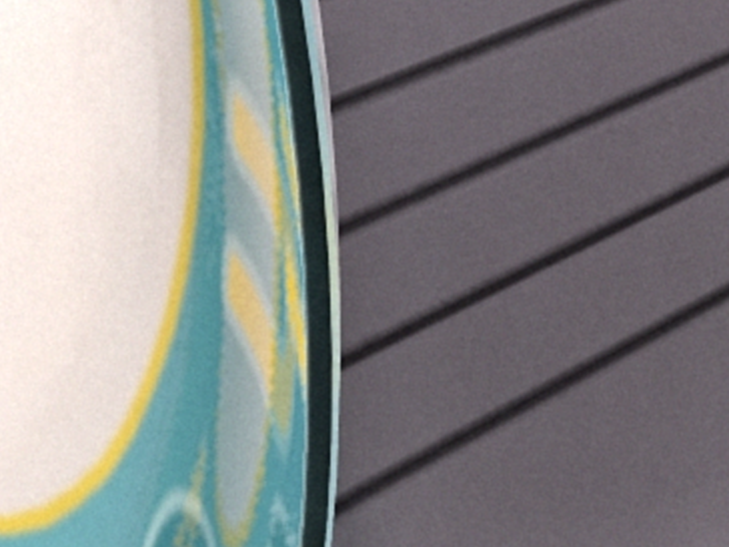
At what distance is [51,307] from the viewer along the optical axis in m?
0.178

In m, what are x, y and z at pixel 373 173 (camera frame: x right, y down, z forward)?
(0.001, -0.009, 0.197)

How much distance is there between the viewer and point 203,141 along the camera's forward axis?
0.156 m

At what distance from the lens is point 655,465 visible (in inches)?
7.84

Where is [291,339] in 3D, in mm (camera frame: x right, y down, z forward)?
(-4, 4, 134)

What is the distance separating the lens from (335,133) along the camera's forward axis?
0.197 m

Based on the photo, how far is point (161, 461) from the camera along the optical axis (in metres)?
0.169

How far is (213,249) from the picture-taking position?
6.19 inches

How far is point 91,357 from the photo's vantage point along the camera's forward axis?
176mm

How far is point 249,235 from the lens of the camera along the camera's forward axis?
15.0cm

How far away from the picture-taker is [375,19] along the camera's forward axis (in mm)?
205
